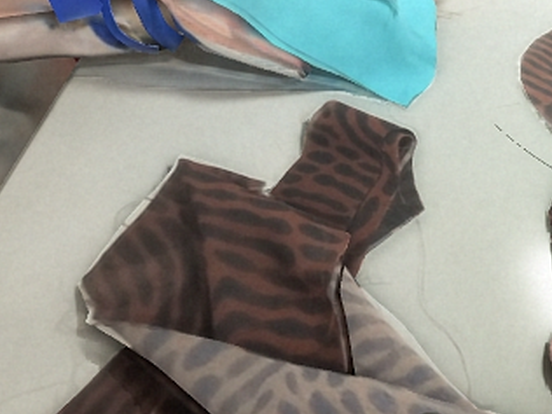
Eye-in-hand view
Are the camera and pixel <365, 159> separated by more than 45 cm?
no
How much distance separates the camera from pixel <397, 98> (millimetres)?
247 mm
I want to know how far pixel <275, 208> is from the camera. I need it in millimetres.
211 mm
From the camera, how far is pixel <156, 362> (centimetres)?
17.7 cm
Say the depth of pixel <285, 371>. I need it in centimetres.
16.6 cm
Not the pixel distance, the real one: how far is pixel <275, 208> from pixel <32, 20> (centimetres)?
21.4 cm
